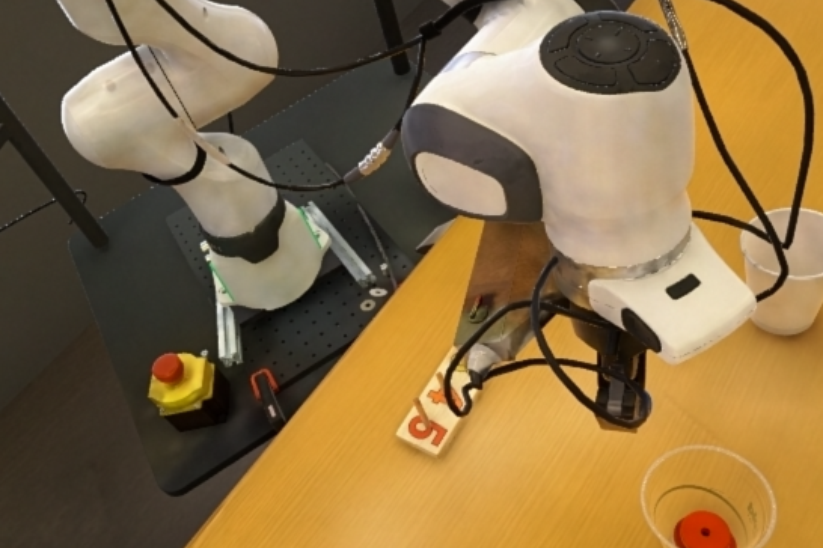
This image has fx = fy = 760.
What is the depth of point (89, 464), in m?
2.203
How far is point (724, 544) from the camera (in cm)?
61.3
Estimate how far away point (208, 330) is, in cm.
113.5
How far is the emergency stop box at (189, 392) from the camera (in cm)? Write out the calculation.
True size ≈ 10.6 cm
Edges: (149, 390), (228, 395)
Size in the image = √((228 − 149)² + (395 − 390)²) = 79 px
Depth = focal length × true size / size in the image = 760 × 10.6 / 79 = 102.0 cm
